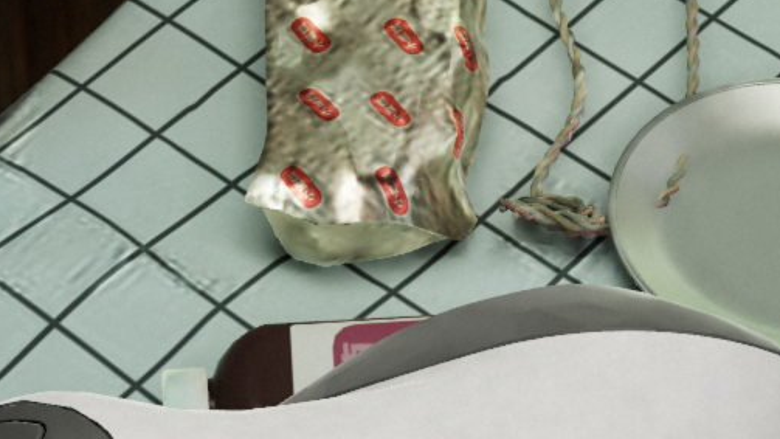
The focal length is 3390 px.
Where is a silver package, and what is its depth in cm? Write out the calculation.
Location: (362, 112)
Opposite edges: (266, 86), (486, 96)
Span in pixels = sqrt((486 - 266)^2 + (96 - 86)^2) = 220 px
True span ≈ 8.0 cm
Depth = focal length * true span / span in pixels = 3390 * 8.0 / 220 = 123.3 cm
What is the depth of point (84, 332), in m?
1.128
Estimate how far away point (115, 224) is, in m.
1.162
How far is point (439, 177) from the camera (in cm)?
116.1
